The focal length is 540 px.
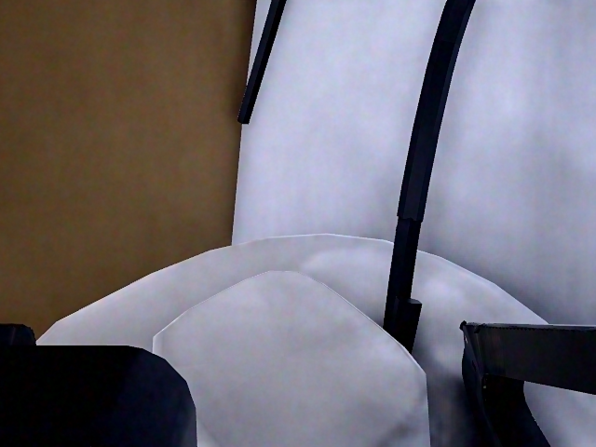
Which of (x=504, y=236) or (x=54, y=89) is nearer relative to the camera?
(x=504, y=236)

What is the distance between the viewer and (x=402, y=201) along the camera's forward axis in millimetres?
114

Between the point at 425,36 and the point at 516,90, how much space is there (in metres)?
0.031

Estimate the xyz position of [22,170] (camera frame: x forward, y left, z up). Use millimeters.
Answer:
(178, 90, 17)

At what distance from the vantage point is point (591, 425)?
0.336 ft

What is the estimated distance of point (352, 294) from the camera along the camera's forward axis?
12.7 cm

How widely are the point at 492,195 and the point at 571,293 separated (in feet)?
0.104

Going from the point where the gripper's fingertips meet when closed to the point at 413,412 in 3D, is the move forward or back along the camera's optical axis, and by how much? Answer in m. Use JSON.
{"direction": "back", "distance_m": 0.026}

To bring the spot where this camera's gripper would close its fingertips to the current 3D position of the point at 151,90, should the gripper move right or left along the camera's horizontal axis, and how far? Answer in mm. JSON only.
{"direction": "left", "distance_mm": 43}

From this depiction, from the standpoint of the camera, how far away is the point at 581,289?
0.133m

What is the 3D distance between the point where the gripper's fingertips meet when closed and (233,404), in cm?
2.6

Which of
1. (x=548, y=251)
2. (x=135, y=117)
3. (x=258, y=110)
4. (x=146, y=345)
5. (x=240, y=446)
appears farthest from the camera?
(x=258, y=110)

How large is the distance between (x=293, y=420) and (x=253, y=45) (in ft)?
0.532

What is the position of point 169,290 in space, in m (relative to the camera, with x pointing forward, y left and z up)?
(0.132, 0.031, -0.016)

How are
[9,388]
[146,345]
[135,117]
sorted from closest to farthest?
[9,388]
[146,345]
[135,117]

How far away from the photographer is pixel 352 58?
0.567 feet

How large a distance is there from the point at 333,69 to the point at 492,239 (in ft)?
0.249

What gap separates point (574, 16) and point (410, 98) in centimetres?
4.8

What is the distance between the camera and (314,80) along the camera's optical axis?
7.40 inches

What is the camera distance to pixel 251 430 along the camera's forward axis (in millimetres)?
80

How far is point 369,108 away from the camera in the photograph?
172 mm

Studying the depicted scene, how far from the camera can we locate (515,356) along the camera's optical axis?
82mm

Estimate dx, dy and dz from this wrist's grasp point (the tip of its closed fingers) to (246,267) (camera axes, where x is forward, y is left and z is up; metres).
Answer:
(0.029, 0.003, 0.015)

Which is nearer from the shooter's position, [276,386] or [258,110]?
[276,386]

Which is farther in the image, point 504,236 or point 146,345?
point 504,236

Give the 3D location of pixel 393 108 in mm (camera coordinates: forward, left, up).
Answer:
(164, -29, 35)

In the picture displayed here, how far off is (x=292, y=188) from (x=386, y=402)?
13.3cm
